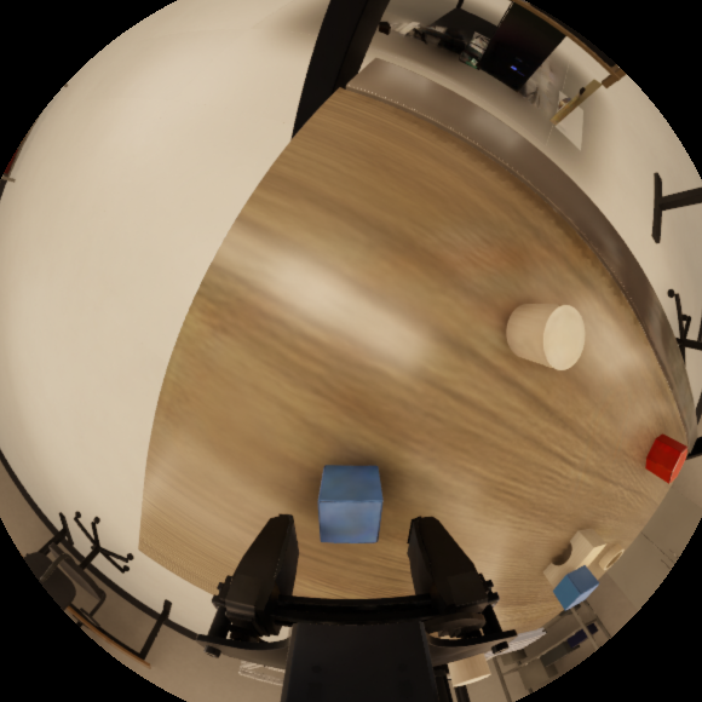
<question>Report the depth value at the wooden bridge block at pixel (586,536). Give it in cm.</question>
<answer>Approximately 13.8 cm.</answer>
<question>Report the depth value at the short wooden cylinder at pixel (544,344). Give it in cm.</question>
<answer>Approximately 9.0 cm.</answer>
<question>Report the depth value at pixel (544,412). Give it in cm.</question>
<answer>Approximately 12.7 cm.</answer>
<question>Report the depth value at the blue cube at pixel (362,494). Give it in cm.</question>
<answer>Approximately 10.6 cm.</answer>
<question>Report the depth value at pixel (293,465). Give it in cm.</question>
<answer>Approximately 13.1 cm.</answer>
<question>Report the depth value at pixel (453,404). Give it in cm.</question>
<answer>Approximately 12.5 cm.</answer>
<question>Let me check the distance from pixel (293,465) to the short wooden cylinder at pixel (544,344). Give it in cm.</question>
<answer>Approximately 13.2 cm.</answer>
